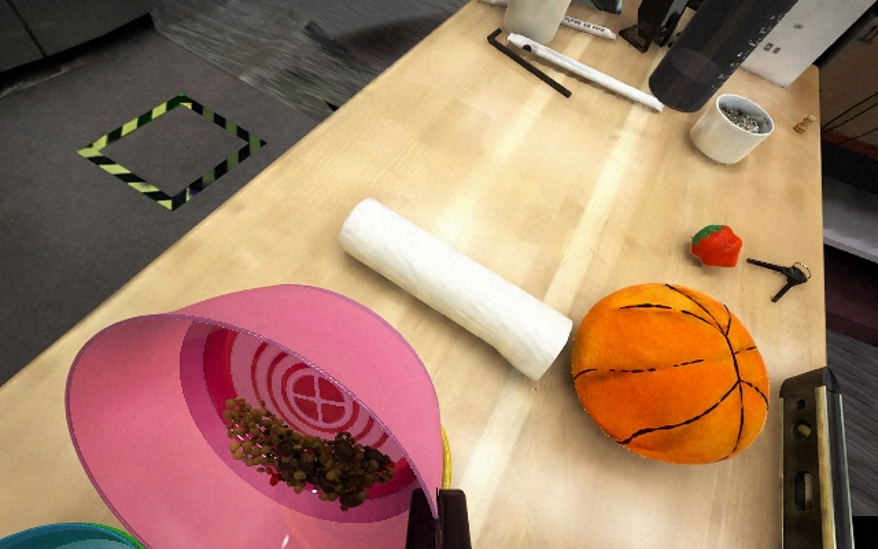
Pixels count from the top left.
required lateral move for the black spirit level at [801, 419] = Right
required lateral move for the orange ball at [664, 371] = Right
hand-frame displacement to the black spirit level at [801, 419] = 315 millimetres right / 89 millimetres down / 232 millimetres forward
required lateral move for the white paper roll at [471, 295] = Right
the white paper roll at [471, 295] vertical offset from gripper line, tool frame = 23 millimetres up
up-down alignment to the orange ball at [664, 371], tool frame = 15 millimetres down
